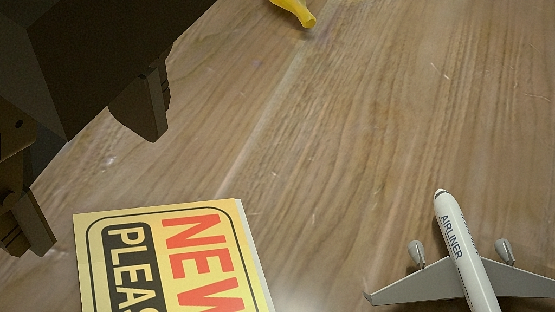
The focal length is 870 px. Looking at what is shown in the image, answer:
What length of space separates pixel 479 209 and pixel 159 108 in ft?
1.063

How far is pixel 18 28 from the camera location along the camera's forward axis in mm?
107

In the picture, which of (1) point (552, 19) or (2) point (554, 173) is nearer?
(2) point (554, 173)

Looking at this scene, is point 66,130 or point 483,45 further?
point 483,45

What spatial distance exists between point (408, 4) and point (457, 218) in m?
0.292

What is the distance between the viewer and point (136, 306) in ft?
1.535

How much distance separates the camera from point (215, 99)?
0.623 metres

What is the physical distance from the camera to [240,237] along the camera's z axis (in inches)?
20.29

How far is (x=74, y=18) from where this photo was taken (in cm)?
11.3

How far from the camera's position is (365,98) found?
642 millimetres

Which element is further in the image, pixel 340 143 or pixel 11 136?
pixel 340 143

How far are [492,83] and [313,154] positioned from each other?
0.175 m

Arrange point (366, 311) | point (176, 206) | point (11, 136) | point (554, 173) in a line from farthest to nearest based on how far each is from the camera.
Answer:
point (554, 173) > point (176, 206) > point (366, 311) > point (11, 136)

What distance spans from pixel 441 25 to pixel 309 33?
0.117 m

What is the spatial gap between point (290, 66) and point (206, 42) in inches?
2.75

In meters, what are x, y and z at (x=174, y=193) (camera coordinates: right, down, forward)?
(-0.065, 0.023, 0.545)

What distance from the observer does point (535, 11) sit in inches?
30.18

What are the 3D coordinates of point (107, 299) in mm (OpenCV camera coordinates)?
(-92, 78, 470)

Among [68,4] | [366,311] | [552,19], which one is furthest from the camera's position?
[552,19]

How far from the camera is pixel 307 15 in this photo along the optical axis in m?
0.688

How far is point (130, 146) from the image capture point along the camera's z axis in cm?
57.5

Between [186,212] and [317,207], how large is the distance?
0.271 ft

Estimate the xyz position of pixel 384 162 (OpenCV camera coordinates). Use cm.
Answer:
(7.2, 0.5, 58.7)
